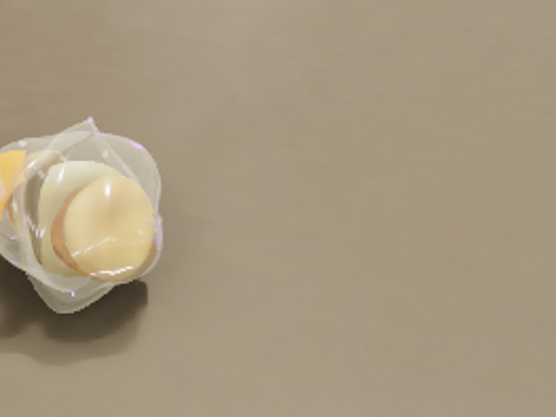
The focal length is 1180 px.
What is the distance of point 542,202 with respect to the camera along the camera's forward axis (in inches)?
12.33

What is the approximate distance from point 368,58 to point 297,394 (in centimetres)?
15.4

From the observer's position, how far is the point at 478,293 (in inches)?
10.98

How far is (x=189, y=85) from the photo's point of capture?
13.62 inches

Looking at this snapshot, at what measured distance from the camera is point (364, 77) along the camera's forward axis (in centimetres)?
36.0

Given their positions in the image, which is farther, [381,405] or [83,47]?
[83,47]

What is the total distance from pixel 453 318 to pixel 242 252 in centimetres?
5.1

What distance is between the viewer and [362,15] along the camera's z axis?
1.298 feet

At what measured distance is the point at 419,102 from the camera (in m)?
0.350

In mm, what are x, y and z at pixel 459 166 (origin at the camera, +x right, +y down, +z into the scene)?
(49, -12, 324)

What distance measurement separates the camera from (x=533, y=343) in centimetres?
26.6

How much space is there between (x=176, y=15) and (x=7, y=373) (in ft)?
0.572

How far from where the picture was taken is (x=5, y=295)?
0.260 meters

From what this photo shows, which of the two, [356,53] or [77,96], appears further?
[356,53]

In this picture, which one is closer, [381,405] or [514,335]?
[381,405]

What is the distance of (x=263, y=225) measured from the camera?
292mm

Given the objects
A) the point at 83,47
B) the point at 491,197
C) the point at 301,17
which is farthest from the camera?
the point at 301,17

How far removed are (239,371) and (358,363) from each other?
0.085 feet

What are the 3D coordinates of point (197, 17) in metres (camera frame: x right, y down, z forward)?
(-0.026, -0.062, 0.383)

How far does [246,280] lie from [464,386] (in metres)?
0.055

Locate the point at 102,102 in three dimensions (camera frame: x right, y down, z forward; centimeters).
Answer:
(-5.0, -3.0, 33.3)

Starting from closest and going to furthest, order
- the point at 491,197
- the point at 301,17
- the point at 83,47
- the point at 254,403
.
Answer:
the point at 254,403, the point at 491,197, the point at 83,47, the point at 301,17
